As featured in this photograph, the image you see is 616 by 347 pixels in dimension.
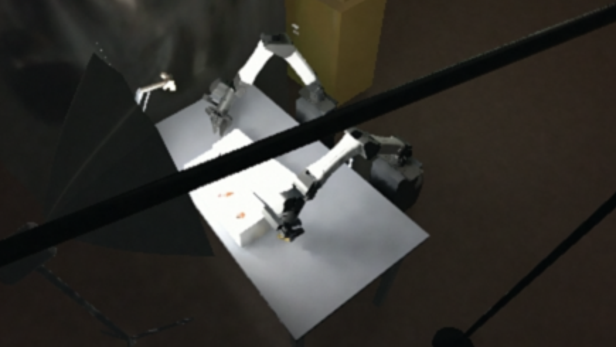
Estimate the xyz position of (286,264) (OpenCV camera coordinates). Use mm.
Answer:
(-78, 325, 1466)

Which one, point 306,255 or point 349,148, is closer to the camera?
point 349,148

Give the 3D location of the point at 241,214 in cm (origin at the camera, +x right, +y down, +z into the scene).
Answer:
(-25.5, 15.7, 153.8)

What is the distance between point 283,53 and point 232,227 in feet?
2.401

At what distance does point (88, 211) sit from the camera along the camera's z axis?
245 mm

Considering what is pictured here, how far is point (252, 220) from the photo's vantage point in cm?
143.0

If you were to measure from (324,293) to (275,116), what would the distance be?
2.847 feet

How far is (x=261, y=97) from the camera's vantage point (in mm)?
1990

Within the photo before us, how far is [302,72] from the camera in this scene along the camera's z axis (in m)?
1.780

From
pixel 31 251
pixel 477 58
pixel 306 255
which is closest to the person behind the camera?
pixel 31 251

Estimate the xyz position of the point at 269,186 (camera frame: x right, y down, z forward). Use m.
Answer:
(-0.150, 0.049, 1.571)

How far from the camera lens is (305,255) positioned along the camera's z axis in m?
1.488

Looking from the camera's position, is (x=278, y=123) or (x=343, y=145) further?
(x=278, y=123)

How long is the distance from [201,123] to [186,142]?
128mm

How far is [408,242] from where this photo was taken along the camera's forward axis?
1.528m

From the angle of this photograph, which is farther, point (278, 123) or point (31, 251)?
point (278, 123)

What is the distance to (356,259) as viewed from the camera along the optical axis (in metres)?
1.483

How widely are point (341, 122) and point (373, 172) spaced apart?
152.0 centimetres

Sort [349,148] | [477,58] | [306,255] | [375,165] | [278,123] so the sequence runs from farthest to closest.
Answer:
1. [278,123]
2. [375,165]
3. [306,255]
4. [349,148]
5. [477,58]

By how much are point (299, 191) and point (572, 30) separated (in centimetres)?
104.7

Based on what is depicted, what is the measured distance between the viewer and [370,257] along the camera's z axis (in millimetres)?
1491

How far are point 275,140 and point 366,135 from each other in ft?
3.835

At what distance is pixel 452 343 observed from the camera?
2.033 meters
